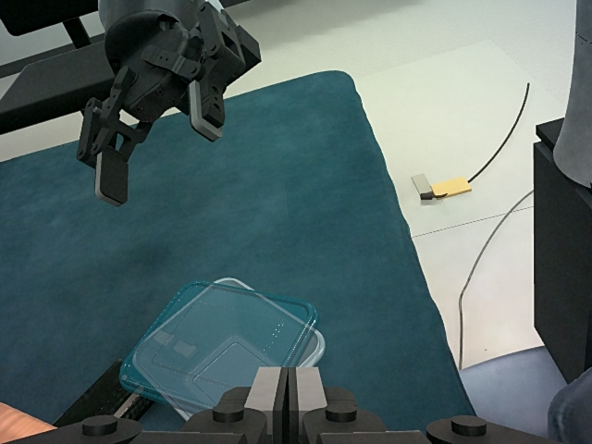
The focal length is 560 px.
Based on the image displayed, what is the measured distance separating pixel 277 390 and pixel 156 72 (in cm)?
33.0

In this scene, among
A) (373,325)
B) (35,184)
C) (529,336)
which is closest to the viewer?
(373,325)

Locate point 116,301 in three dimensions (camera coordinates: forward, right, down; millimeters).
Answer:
(618, -200, 88)

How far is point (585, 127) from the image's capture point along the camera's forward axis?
0.532 meters

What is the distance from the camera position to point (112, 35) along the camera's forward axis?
0.408 meters

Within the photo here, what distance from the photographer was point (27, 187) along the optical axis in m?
0.899

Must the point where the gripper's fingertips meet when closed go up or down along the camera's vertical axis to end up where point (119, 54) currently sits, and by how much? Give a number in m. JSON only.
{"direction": "up", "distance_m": 0.171}

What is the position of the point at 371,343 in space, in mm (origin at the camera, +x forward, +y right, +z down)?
(482, 65, 105)

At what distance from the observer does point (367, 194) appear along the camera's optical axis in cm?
64.5

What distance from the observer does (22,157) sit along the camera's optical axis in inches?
39.22

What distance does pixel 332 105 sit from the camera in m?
0.835

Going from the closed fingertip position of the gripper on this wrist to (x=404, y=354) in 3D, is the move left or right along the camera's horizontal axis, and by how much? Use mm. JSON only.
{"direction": "right", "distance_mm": 92}

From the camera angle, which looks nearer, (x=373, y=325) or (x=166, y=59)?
(x=166, y=59)

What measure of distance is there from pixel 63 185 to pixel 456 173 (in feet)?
3.990

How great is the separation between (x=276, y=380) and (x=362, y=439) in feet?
0.175

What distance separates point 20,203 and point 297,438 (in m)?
0.879

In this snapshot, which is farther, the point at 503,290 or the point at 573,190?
the point at 503,290

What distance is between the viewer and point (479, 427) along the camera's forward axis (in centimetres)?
7.8

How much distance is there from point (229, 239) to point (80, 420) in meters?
0.251

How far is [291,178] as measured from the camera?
0.714 m

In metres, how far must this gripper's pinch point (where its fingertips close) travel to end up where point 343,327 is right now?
0.386

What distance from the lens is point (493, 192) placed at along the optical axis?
161.0 centimetres

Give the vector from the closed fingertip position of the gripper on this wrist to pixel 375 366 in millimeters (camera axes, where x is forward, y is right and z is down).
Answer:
(340, 67, 76)

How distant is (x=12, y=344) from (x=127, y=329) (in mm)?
140

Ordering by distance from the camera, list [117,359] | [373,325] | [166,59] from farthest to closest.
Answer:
[117,359], [373,325], [166,59]

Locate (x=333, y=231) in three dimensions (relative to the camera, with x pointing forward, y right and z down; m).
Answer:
(0.610, 0.041, 0.011)

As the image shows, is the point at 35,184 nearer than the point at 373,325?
No
